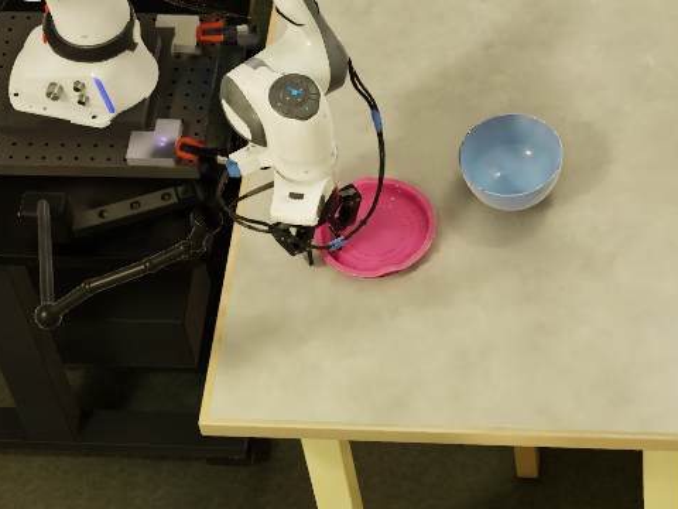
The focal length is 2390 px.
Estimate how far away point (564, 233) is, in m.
3.41
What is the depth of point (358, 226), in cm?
328.4
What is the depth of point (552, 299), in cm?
334.9
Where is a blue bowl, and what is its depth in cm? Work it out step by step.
Location: (516, 143)
Endpoints: (459, 161), (561, 161)
Size in the image = 561 - 459 = 102 px
Actual size: about 14.7 cm
Distance = focal length * actual size / size in the image = 2390 * 14.7 / 102 = 344.4 cm
